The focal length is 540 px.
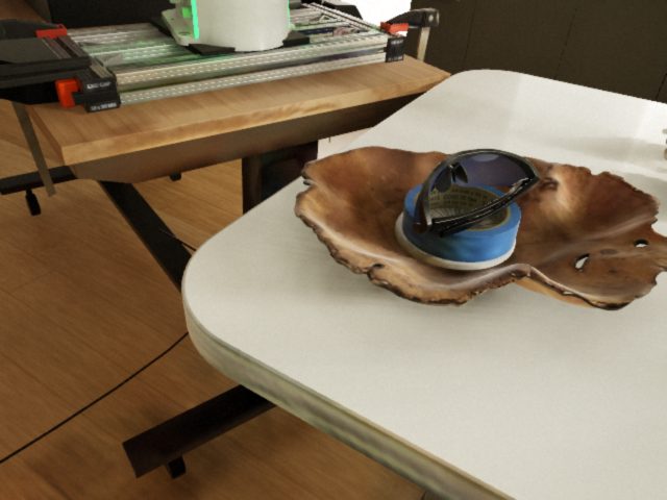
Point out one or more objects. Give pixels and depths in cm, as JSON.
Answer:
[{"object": "black sunglasses", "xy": [482, 168], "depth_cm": 47.0}]

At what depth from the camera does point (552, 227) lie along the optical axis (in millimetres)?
481

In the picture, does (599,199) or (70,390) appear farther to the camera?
(70,390)

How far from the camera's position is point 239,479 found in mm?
1056

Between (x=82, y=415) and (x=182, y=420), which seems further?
(x=82, y=415)

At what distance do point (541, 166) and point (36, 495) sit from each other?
3.444 ft

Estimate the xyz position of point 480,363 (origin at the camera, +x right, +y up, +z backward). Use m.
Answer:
(0.104, -0.079, -0.377)

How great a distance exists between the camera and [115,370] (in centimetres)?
126.1

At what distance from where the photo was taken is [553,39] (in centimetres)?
230.4

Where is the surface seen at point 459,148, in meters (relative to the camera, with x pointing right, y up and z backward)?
(0.154, 0.125, -0.659)

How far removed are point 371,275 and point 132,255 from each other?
4.629ft

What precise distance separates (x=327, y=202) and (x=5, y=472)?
97.6 centimetres

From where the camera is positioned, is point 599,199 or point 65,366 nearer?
point 599,199

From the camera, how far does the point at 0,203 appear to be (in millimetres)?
1815

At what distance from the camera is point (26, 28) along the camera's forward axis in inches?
29.02

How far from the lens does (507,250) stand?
0.437m

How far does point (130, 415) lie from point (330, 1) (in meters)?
0.949

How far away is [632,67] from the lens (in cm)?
219.3
